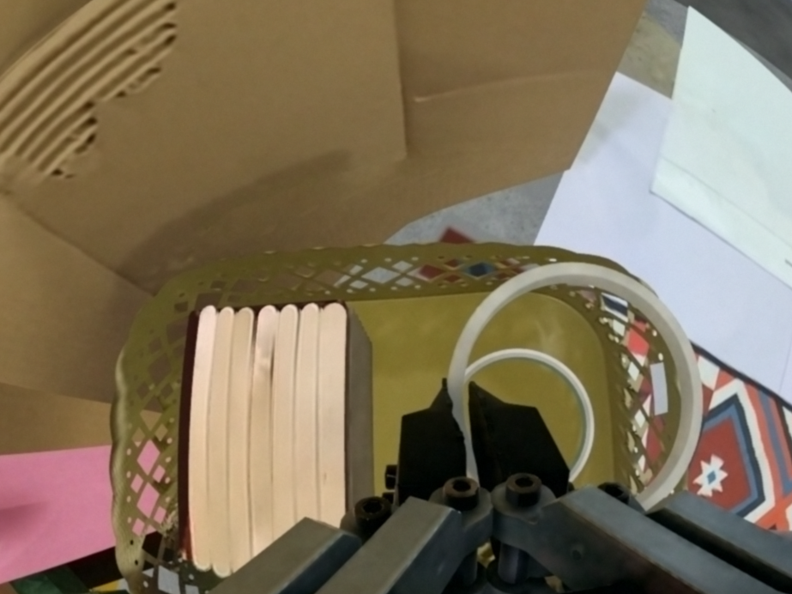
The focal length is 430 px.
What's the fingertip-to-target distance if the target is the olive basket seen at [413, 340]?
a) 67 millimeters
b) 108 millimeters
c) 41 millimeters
b) 108 millimeters
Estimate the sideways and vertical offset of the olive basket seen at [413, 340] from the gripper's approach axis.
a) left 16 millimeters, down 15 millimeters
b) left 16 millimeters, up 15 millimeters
a) left 16 millimeters, down 15 millimeters
